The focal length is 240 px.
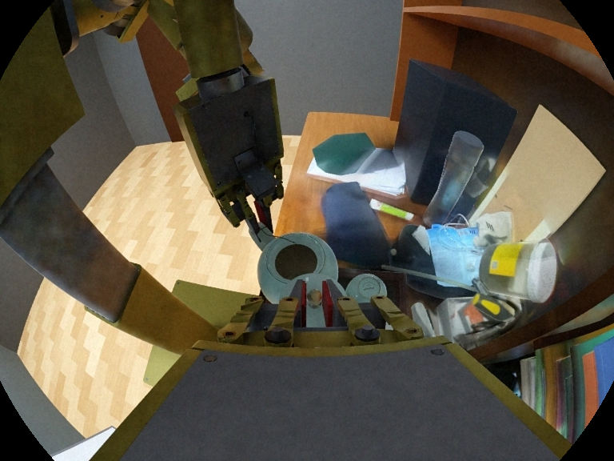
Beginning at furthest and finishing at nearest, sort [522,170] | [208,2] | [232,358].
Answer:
[522,170], [208,2], [232,358]

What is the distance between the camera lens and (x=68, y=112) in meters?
0.173

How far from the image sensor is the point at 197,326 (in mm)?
604

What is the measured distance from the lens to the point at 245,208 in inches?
10.63

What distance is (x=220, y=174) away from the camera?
214 millimetres

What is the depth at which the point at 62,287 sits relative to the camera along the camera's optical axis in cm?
21.0

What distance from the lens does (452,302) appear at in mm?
326

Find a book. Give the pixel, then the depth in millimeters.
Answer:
(540,356), 105 millimeters

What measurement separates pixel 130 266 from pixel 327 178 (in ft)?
1.614

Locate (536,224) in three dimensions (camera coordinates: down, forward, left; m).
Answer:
(-0.010, 0.267, -0.395)

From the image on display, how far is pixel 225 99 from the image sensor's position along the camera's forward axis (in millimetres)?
169

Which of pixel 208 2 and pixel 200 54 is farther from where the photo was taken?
pixel 200 54

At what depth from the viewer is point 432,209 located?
449mm

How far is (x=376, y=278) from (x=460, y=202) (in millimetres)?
323

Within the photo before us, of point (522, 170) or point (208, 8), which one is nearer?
point (208, 8)

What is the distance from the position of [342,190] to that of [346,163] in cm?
6.5

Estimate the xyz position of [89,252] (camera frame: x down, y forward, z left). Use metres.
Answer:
(0.036, 0.265, 0.353)

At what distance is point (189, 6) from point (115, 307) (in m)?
0.464

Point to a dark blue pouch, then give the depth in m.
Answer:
(348,215), 0.488 m
